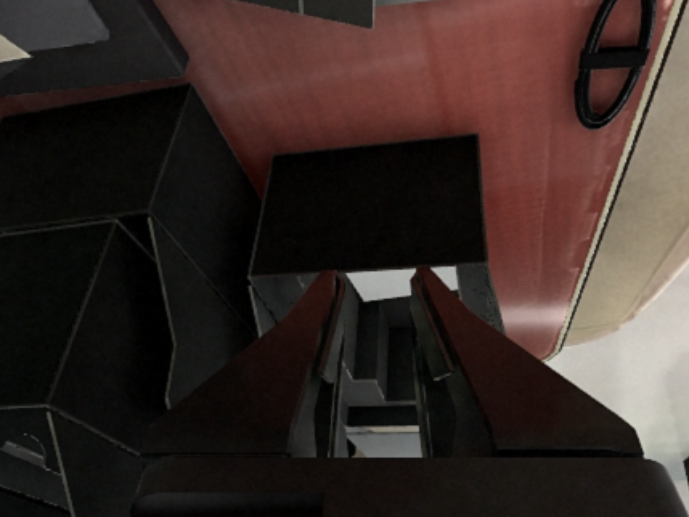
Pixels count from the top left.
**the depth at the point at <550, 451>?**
About 7.8 cm

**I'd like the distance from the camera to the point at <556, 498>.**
About 7.1 cm

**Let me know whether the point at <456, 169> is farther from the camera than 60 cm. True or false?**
False

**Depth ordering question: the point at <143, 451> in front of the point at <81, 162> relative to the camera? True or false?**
True

